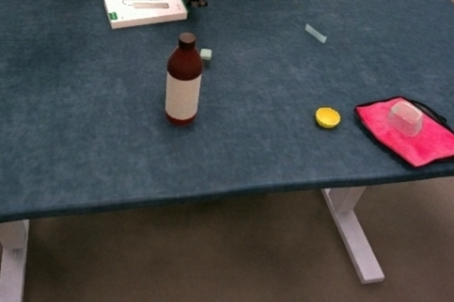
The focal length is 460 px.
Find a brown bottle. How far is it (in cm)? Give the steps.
Position in the image: (178, 91)
Edges: (166, 85), (200, 86)
Size in pixels = sqrt((200 - 166)^2 + (86 - 85)^2) = 34 px
Real size: about 6.2 cm
Distance = focal length * real size / size in pixels = 460 * 6.2 / 34 = 83.9 cm
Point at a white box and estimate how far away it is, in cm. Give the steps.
Position in the image: (167, 7)
Edges: (107, 13), (184, 2)
Size in pixels = sqrt((184 - 107)^2 + (13 - 2)^2) = 78 px
Real size: about 20.3 cm
Distance = focal length * real size / size in pixels = 460 * 20.3 / 78 = 119.7 cm
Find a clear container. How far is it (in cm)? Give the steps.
Position in the image: (406, 121)
Edges: (391, 108), (421, 128)
Size in pixels = sqrt((421 - 391)^2 + (128 - 108)^2) = 36 px
Real size: about 7.2 cm
Distance = focal length * real size / size in pixels = 460 * 7.2 / 36 = 92.0 cm
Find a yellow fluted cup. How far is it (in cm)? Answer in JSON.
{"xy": [329, 115], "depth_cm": 94.2}
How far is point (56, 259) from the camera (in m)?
1.480
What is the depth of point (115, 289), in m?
1.419
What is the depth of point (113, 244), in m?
1.524
